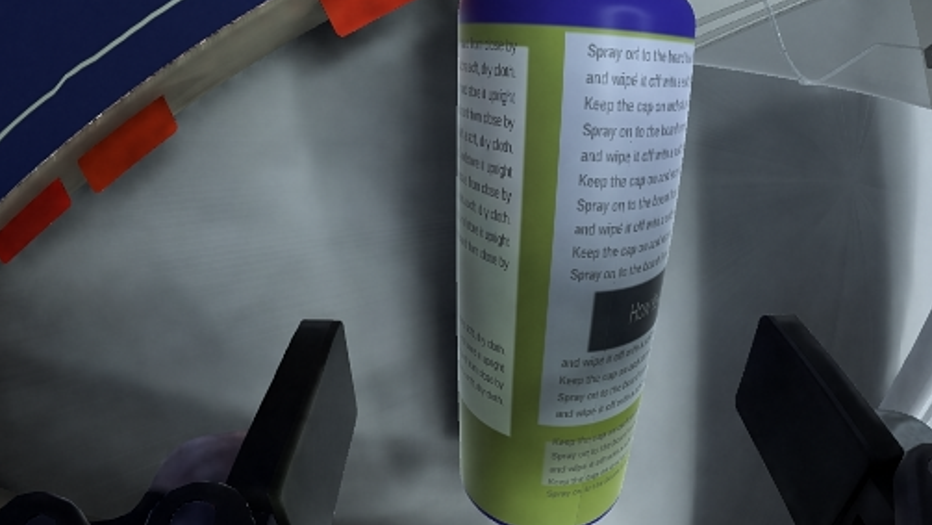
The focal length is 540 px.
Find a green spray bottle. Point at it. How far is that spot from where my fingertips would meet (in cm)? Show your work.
Where the fingertips would meet: pixel (554, 341), depth ≈ 9.8 cm
Green spray bottle: pixel (558, 255), depth ≈ 10.3 cm
Ahead = object depth − fingertip depth = 10.3 − 9.8 = 0.5 cm
Right of the fingertips ≈ 0.1 cm
Down from the fingertips ≈ -1.6 cm
Straight-line distance = √(ahead² + right² + down²) = √(0.5² + 0.1² + (-1.6)²) = 1.7 cm
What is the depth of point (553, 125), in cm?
9.3
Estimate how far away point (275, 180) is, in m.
0.139
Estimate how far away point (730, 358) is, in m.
0.217
